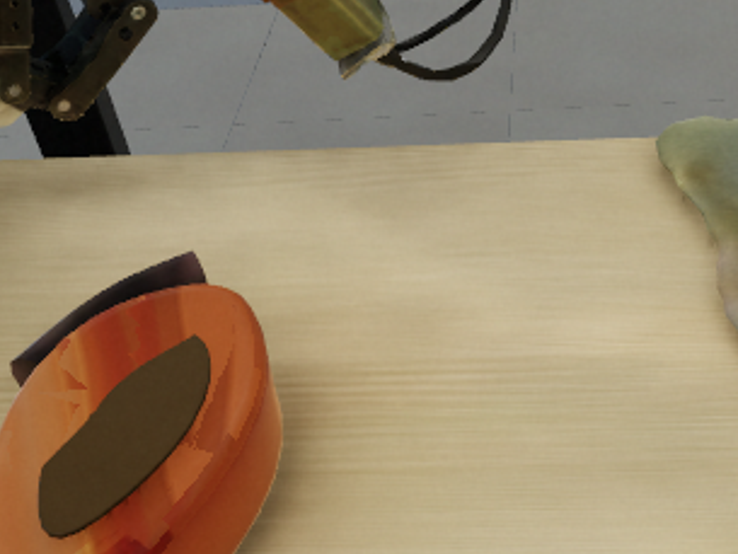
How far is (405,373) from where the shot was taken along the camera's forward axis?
38.6 centimetres

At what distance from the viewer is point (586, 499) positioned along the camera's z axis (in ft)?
1.082

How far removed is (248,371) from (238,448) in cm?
2.6

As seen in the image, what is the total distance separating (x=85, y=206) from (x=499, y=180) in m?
0.164

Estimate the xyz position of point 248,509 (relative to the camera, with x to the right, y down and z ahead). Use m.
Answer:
(-0.033, 0.065, 0.336)

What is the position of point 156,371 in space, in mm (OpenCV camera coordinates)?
(-59, 27, 348)

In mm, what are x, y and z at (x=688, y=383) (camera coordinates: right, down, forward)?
(99, 33, 360)

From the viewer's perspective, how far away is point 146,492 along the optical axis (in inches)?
12.33

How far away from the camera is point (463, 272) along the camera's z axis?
1.392ft

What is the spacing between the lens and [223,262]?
45.2cm

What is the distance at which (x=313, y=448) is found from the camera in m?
0.366

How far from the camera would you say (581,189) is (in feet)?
1.489

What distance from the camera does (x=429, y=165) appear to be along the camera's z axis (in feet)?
1.588

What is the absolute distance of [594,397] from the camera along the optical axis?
1.188 feet
